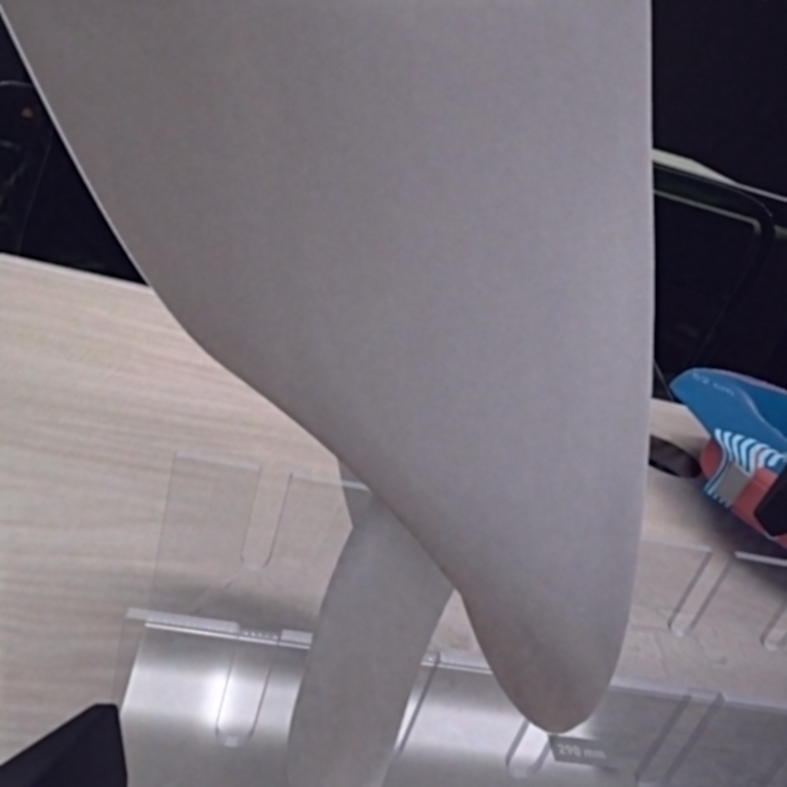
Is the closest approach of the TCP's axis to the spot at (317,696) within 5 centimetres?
yes
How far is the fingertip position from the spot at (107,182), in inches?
Close to 3.2 inches.
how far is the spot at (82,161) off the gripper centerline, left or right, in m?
0.045 metres to the left to line up with the spot at (82,161).
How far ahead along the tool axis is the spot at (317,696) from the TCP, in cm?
1.7 centimetres more.
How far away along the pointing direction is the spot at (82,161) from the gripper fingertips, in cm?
Approximately 1.1 centimetres.
